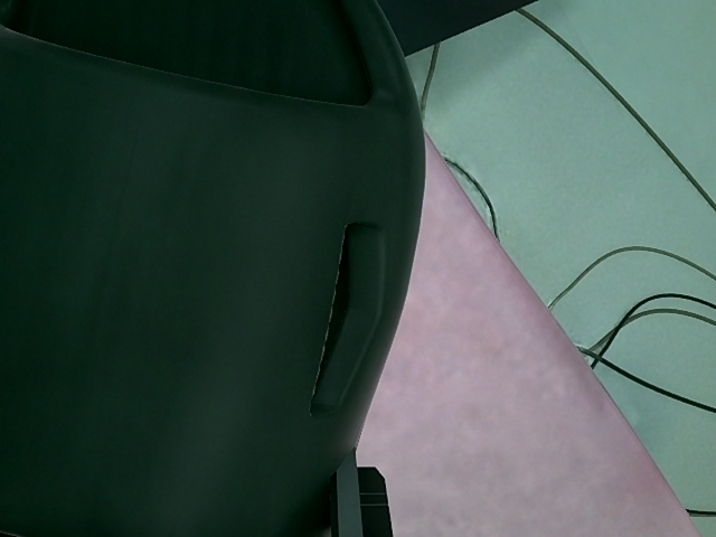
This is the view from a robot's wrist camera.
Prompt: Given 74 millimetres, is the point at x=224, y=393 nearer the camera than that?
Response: no

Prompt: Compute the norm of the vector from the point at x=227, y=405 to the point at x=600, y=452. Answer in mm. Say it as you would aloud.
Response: two hundred seventy-nine millimetres

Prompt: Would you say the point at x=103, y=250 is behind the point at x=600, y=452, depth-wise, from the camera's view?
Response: no

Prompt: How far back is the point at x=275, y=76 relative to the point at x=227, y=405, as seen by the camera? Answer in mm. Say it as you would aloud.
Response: twenty-seven millimetres

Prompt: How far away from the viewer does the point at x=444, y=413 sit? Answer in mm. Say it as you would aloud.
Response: three hundred thirty-four millimetres

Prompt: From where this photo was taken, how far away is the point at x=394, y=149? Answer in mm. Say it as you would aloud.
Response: one hundred fifty-six millimetres

